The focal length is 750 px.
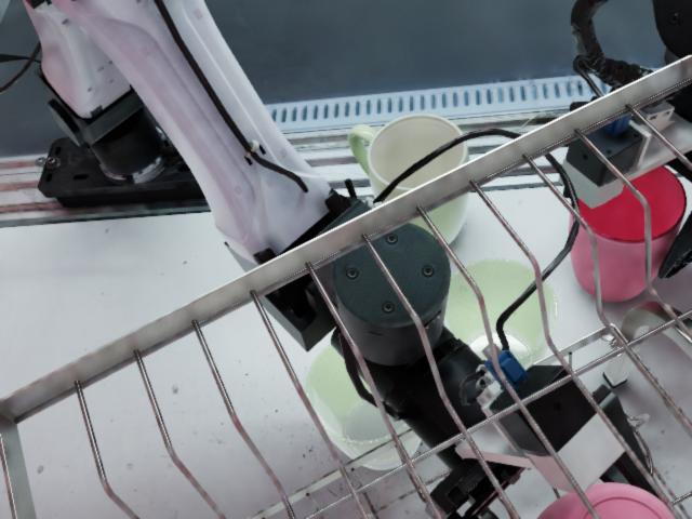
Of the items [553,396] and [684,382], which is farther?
[684,382]

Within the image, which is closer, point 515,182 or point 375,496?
point 375,496

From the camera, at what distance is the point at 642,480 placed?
0.385m

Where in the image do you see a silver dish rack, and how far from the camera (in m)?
[68,377], 0.268 m

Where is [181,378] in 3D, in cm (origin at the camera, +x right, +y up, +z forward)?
(-13.9, -10.1, 62.9)

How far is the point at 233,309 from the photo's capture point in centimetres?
27.9

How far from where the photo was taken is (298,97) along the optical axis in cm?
79.0

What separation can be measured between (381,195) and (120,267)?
39.6cm

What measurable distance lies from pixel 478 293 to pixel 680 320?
0.088 m

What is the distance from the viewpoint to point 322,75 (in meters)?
0.802

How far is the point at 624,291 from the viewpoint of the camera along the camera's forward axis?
1.869ft

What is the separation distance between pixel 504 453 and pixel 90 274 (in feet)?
1.594

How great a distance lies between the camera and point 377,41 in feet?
2.675

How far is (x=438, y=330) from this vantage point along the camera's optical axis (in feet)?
1.263

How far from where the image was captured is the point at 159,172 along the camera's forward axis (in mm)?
724

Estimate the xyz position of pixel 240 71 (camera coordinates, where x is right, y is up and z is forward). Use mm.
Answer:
(-55, 97, 387)

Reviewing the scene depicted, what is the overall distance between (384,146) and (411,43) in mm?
237

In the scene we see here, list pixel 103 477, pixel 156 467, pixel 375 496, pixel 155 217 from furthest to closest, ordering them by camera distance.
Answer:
pixel 155 217 → pixel 156 467 → pixel 375 496 → pixel 103 477
